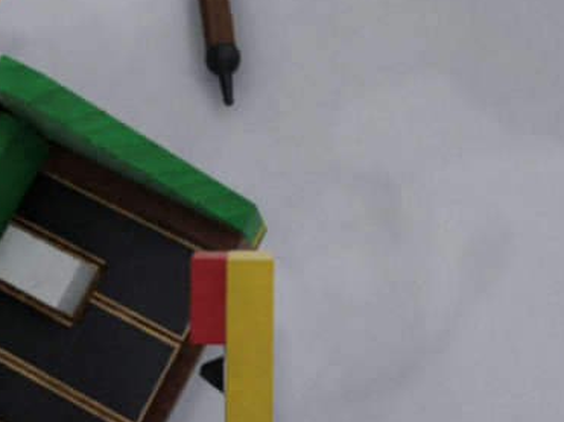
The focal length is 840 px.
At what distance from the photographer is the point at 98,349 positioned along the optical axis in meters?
0.223

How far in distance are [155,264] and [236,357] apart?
0.089 meters

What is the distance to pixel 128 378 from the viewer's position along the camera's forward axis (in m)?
0.221

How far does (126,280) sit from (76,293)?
0.045 ft

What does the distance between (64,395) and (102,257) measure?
0.038 metres

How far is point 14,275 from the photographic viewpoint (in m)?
0.220

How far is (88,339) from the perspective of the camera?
224 mm

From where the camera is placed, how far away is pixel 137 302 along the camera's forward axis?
22.5cm

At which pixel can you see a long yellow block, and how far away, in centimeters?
(219, 293), 14.3 centimeters

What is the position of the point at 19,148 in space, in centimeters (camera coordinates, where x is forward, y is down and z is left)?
(21.6, -1.6, 6.8)

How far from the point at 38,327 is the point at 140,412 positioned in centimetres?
3.6

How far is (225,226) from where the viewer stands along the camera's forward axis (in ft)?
0.740

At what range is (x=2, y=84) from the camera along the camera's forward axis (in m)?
0.193

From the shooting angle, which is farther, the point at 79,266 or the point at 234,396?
the point at 79,266

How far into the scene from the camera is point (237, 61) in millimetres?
307

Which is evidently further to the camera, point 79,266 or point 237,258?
point 79,266

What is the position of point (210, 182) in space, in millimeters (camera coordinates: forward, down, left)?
(215, -7, 18)
